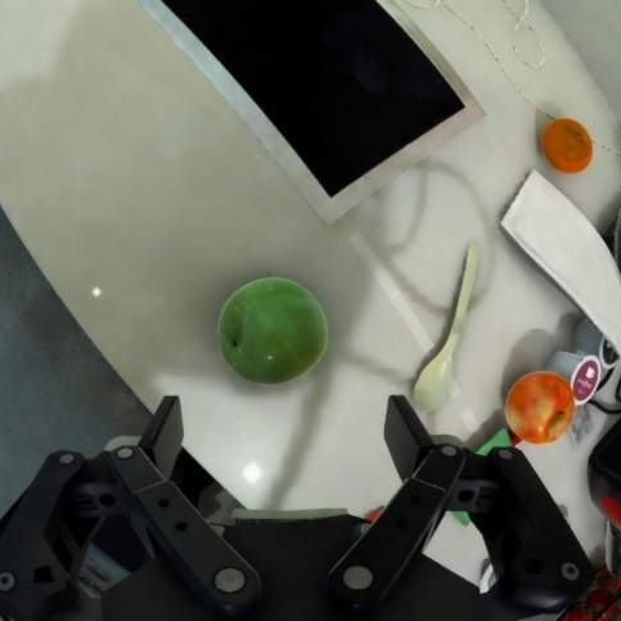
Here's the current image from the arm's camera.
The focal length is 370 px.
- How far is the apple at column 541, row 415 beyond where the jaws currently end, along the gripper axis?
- ~6.9 cm
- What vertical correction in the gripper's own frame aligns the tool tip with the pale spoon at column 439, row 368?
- 4.5 cm down
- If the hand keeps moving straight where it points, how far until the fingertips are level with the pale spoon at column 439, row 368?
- ~12.3 cm
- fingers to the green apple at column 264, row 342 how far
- ~5.7 cm
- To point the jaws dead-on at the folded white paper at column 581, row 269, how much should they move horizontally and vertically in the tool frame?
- 27.4 cm right, 4.7 cm up
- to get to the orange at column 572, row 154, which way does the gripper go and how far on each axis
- 25.6 cm right, 15.0 cm up, 11.9 cm forward
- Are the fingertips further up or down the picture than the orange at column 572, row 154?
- down
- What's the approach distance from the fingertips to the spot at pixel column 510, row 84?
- ~16.6 cm
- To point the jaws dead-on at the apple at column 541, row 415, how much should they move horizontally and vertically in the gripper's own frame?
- 21.8 cm right, 7.0 cm down
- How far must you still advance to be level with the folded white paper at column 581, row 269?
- ~11.4 cm
